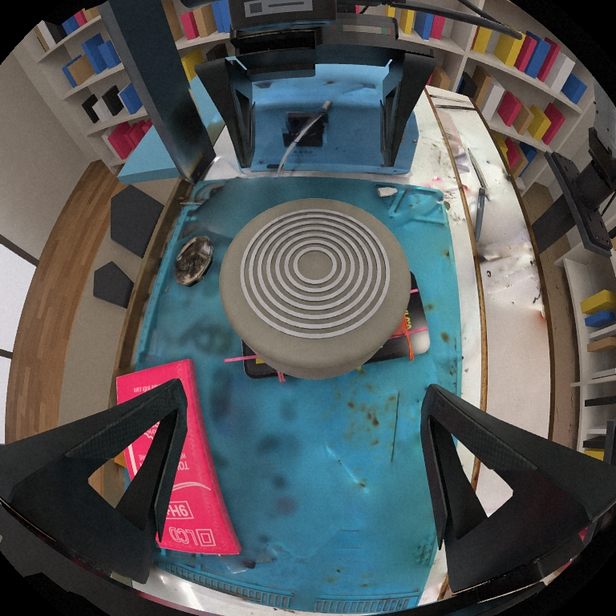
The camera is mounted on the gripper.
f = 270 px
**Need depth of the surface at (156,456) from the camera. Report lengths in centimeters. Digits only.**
7.6

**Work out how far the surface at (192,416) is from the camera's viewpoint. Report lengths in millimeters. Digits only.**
196

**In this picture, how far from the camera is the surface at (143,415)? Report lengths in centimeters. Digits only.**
6.7

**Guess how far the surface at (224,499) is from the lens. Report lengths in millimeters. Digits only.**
184

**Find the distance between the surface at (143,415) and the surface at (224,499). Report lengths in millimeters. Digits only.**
178

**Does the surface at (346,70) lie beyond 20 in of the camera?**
nope

